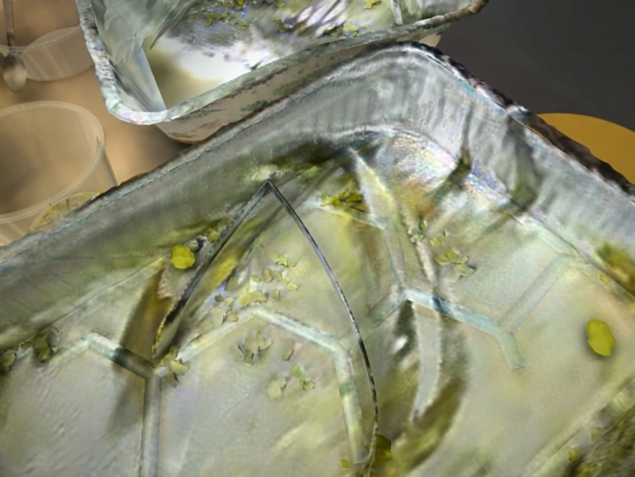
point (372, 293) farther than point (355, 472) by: 6 centimeters
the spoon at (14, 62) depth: 47 centimeters
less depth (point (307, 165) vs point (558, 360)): point (558, 360)
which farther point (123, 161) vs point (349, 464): point (123, 161)
